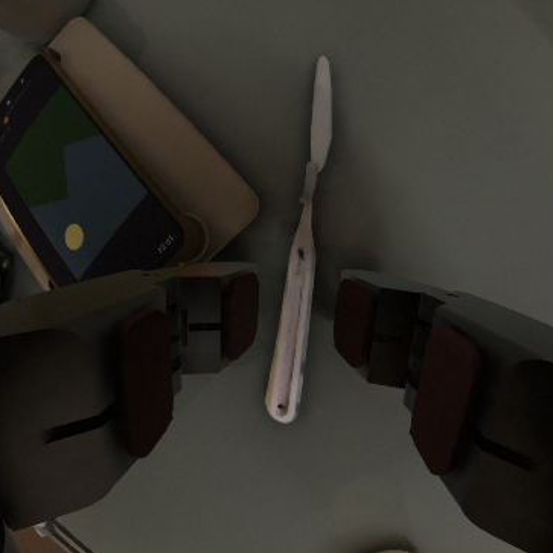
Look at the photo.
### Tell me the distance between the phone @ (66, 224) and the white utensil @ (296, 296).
119 millimeters

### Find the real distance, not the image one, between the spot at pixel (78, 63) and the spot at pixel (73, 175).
74 millimeters

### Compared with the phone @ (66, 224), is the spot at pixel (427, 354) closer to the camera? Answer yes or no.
Yes

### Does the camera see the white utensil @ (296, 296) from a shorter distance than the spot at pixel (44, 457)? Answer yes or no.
No

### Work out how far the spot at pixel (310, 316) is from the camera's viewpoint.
164 millimeters

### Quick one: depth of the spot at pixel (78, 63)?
148 millimeters

